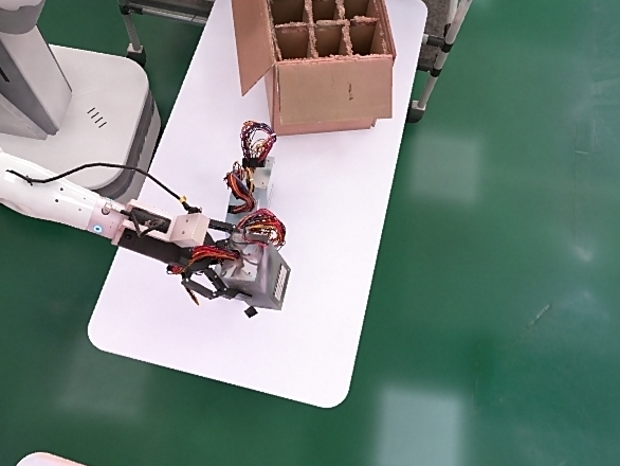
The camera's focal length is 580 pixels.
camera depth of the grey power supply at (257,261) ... 0.94 metres
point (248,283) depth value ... 0.95 metres
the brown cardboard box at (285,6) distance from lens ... 1.36 metres
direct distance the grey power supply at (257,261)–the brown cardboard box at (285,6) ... 0.71 metres
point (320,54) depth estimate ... 1.40 metres
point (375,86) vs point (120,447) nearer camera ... Point (375,86)
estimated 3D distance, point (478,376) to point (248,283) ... 1.18 metres
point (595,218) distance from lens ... 2.11 metres
